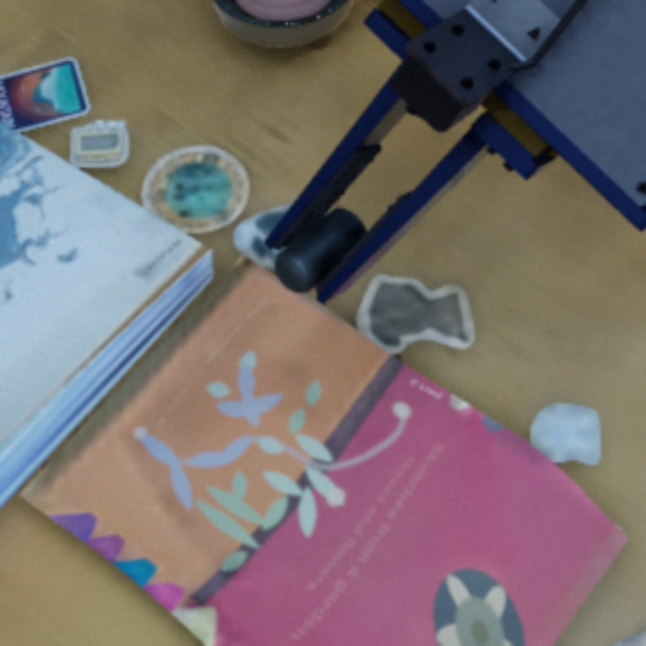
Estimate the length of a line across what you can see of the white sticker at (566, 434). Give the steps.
Actual span ≈ 3.3 cm
Opposite edges: (530, 434), (600, 434)
Span in the image = 600 - 530 = 70 px
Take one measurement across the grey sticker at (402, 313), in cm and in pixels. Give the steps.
Actual span ≈ 5.9 cm
Opposite edges: (358, 313), (471, 313)
Span in the image = 471 - 358 = 113 px
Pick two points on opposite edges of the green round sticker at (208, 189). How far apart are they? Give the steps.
Actual span ≈ 6.1 cm
Opposite edges: (142, 189), (249, 189)
Span in the image = 249 - 142 = 107 px
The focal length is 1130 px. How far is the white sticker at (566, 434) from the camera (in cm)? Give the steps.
Depth = focal length · actual span / span in the image = 1130 · 3.3 / 70 = 53.3 cm
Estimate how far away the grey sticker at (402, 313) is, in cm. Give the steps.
Depth = focal length · actual span / span in the image = 1130 · 5.9 / 113 = 59.0 cm
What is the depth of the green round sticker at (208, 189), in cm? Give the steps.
Depth = focal length · actual span / span in the image = 1130 · 6.1 / 107 = 64.4 cm
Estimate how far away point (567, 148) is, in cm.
36.2
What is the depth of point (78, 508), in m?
0.539
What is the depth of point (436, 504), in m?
0.524
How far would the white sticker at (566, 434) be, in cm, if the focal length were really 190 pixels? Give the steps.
Depth = focal length · actual span / span in the image = 190 · 3.3 / 70 = 9.0 cm
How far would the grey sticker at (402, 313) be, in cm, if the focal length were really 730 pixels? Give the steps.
Depth = focal length · actual span / span in the image = 730 · 5.9 / 113 = 38.1 cm
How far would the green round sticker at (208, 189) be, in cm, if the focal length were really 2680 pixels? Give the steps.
Depth = focal length · actual span / span in the image = 2680 · 6.1 / 107 = 152.8 cm
